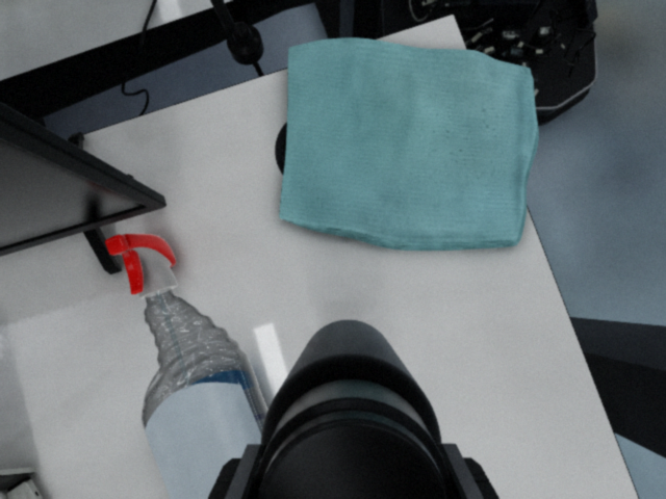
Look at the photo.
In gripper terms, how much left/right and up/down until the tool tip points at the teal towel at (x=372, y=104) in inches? About 1.3 inches right and 8.0 inches up.
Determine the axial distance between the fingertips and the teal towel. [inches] Roughly 12.9 inches ahead of the tips.
